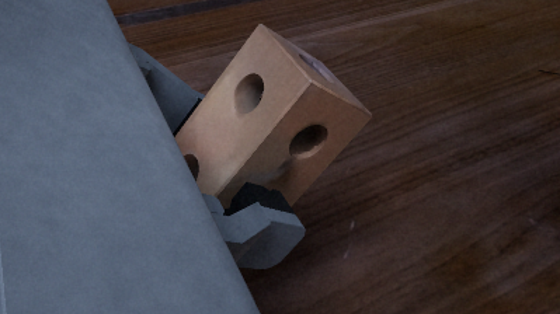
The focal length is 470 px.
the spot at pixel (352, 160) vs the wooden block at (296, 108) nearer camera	the wooden block at (296, 108)
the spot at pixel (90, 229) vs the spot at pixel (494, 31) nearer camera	the spot at pixel (90, 229)
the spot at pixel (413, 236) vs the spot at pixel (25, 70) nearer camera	the spot at pixel (25, 70)
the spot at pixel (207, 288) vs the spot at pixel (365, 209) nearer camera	the spot at pixel (207, 288)
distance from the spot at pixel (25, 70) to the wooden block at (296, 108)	0.060 meters
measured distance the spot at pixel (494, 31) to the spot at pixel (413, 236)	0.237 meters
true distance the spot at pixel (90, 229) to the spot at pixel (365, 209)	0.196 meters
